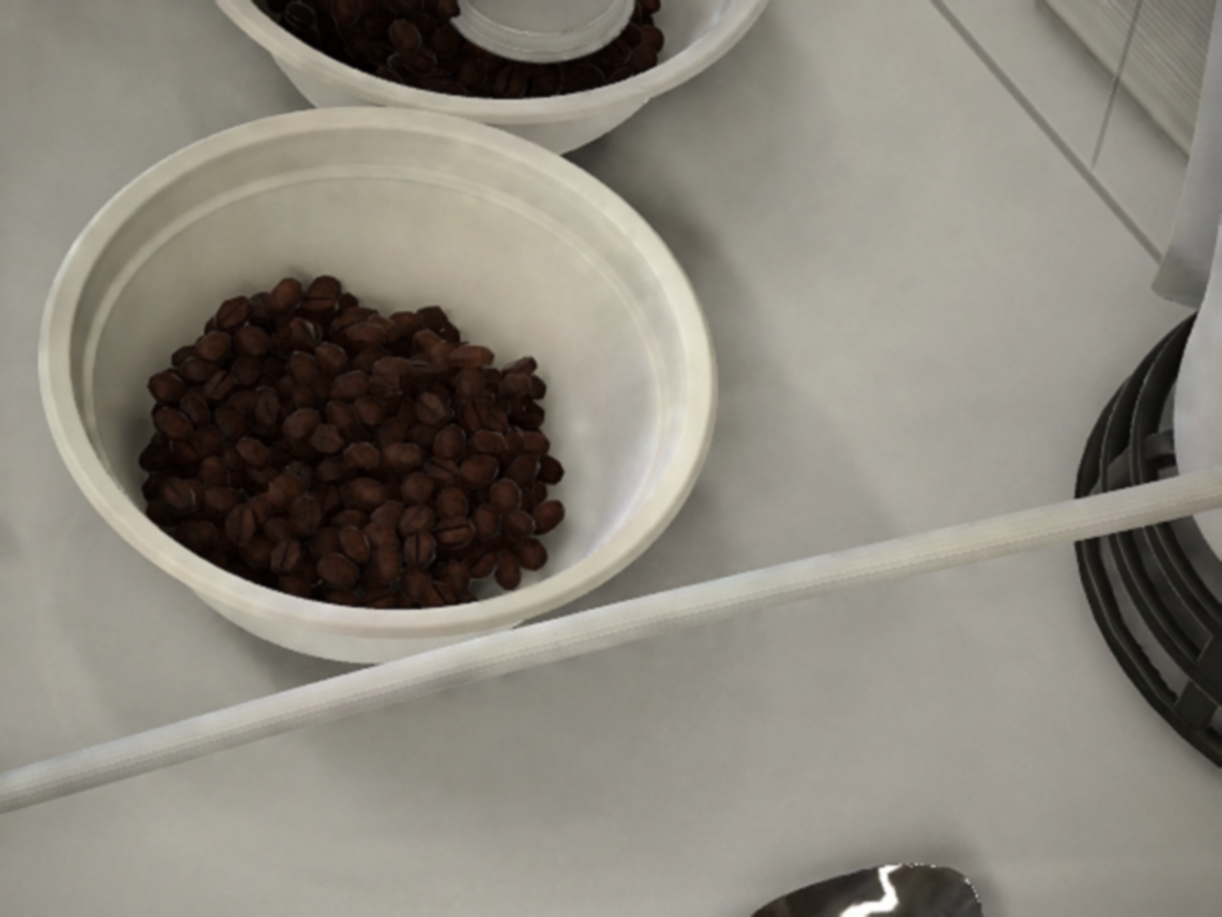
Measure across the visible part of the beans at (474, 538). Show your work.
Physical size ≈ 2.3 cm
Opposite edges: (439, 544), (532, 531)
Size in the image = √((532 − 439)² + (544 − 531)²) = 94 px
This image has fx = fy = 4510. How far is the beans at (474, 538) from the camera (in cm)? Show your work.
Depth = focal length × physical size / size in the image = 4510 × 2.3 / 94 = 110.4 cm
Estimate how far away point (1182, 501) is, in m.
0.93
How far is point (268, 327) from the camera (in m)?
1.09
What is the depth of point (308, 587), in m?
1.05
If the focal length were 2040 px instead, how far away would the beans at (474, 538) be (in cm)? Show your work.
Depth = focal length × physical size / size in the image = 2040 × 2.3 / 94 = 49.9 cm
